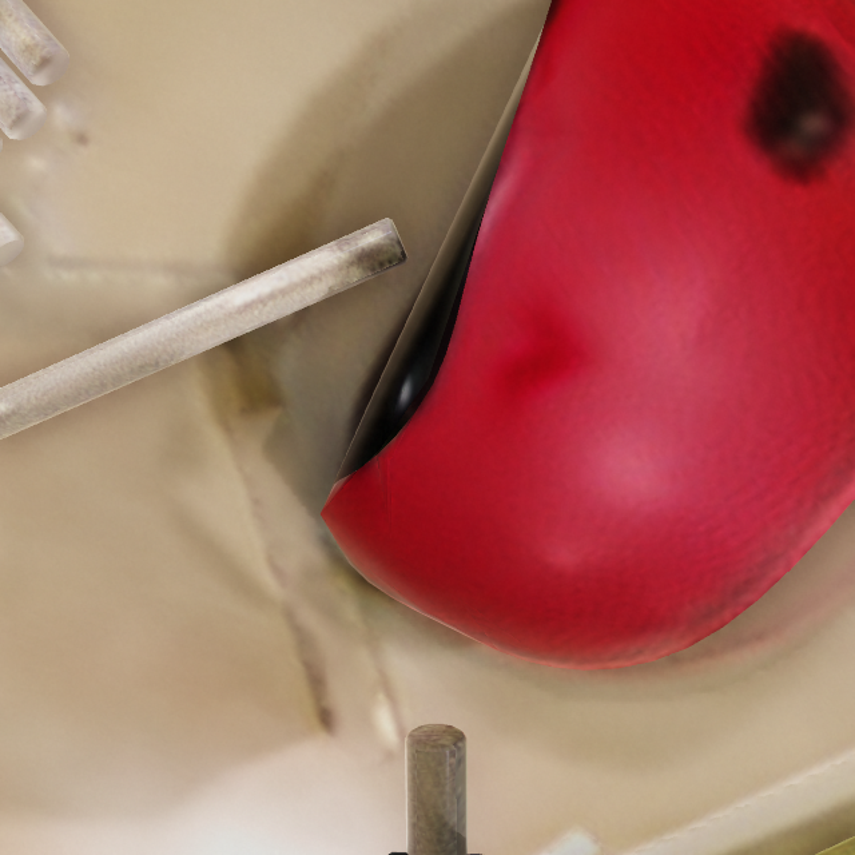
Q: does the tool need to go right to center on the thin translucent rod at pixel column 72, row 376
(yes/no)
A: no
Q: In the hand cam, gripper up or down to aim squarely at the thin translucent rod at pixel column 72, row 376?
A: up
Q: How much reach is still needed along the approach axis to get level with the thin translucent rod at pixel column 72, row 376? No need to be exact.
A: 4 centimeters
